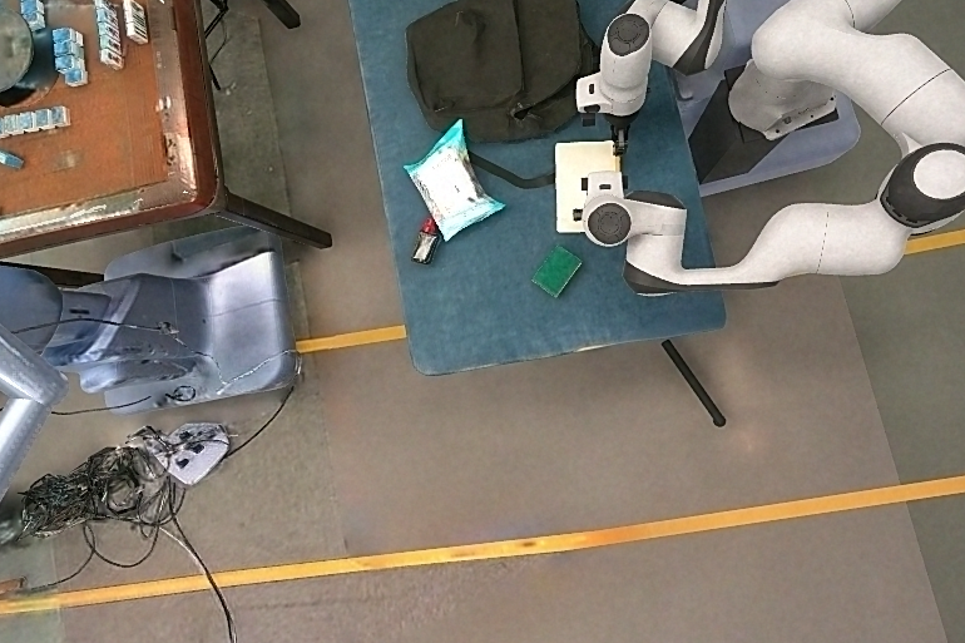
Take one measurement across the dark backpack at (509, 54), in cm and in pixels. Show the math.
Physical span ~ 42.8 cm
Edge pixels: (427, 122), (576, 0)
Span in pixels = sqrt((576 - 427)**2 + (122 - 0)**2) = 193 px
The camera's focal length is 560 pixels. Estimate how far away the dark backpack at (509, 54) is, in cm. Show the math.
Depth = focal length * physical span / span in pixels = 560 * 42.8 / 193 = 124.2 cm
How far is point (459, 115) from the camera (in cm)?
130.5
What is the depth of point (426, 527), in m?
2.068
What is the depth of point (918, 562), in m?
1.862
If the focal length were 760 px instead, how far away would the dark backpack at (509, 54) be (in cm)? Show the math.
Depth = focal length * physical span / span in pixels = 760 * 42.8 / 193 = 168.5 cm
